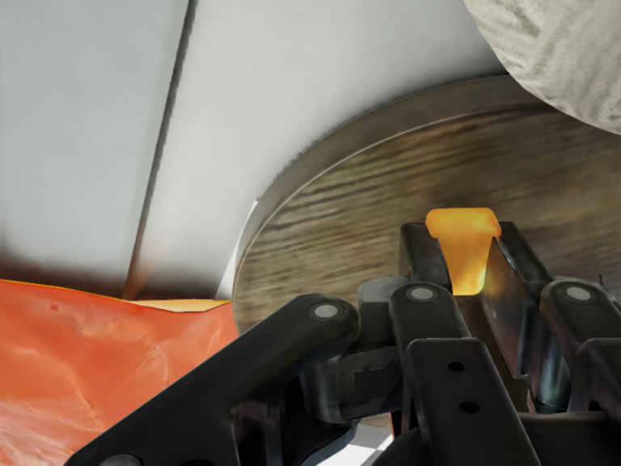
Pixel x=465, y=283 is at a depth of 16 centimetres.
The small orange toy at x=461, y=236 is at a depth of 15 centimetres.
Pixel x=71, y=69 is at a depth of 16 centimetres.
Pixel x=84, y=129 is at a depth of 17 centimetres.
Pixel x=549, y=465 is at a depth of 8 centimetres.
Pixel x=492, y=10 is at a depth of 10 centimetres.
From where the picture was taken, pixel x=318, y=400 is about 12 centimetres away.
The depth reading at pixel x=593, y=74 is 9 centimetres.
